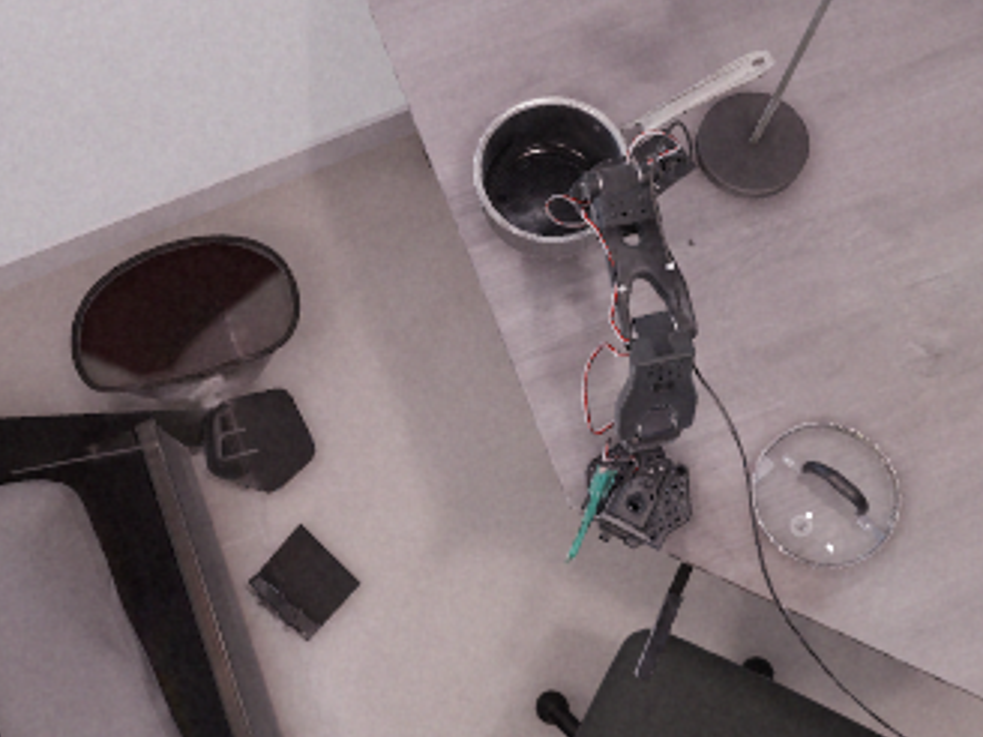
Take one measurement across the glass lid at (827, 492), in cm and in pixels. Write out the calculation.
Actual span ≈ 14.4 cm
Endpoints: (827, 423), (827, 568)
Span in the image = 568 − 423 = 145 px
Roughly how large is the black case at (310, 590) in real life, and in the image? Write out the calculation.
Actual span ≈ 14.1 cm
Endpoints: (273, 556), (335, 613)
Span in the image = √((335 − 273)² + (613 − 556)²) = 84 px
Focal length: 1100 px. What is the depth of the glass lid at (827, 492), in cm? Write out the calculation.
Depth = focal length × actual span / span in the image = 1100 × 14.4 / 145 = 109.2 cm
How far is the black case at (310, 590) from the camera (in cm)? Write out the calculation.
Depth = focal length × actual span / span in the image = 1100 × 14.1 / 84 = 184.6 cm
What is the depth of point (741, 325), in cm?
113.4
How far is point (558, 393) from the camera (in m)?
1.122
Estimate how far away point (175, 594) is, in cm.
158.4
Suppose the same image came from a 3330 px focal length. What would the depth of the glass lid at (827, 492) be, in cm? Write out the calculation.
Depth = focal length × actual span / span in the image = 3330 × 14.4 / 145 = 330.7 cm
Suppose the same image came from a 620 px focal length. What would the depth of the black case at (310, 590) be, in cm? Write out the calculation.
Depth = focal length × actual span / span in the image = 620 × 14.1 / 84 = 104.1 cm
